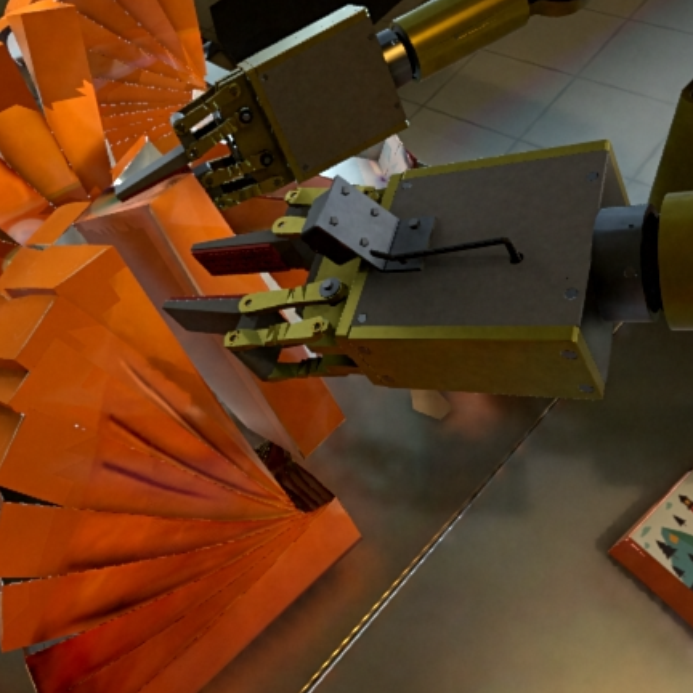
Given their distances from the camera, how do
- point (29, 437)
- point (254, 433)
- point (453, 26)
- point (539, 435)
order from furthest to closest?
1. point (539, 435)
2. point (254, 433)
3. point (453, 26)
4. point (29, 437)

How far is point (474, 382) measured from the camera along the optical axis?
0.289m

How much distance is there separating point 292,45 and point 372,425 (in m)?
0.390

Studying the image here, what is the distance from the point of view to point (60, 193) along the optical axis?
2.131ft

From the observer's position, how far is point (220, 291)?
52.4 centimetres

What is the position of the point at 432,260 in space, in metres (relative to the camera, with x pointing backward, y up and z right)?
(-0.291, 0.035, 0.033)

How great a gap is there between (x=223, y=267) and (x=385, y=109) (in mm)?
206

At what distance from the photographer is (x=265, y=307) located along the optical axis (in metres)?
0.328

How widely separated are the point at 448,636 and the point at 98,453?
1.112 feet

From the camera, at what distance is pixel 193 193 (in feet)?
1.653

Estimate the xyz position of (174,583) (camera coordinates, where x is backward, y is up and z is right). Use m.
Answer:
(-0.520, -0.170, -0.126)

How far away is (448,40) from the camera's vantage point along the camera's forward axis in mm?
507

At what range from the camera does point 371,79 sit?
0.506 m

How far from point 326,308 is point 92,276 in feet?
0.687

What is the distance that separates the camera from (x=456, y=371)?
28.5 cm

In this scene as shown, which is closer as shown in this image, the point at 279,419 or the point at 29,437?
the point at 29,437

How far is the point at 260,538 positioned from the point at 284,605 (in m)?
0.077

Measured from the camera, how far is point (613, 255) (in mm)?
256

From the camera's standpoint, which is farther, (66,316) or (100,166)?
(100,166)

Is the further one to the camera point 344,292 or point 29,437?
point 29,437

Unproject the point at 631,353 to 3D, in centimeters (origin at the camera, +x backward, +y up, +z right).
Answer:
(-75.6, -0.4, 27.8)

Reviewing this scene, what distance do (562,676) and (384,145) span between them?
0.602 meters

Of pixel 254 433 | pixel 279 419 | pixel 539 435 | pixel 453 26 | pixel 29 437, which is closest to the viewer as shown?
pixel 29 437
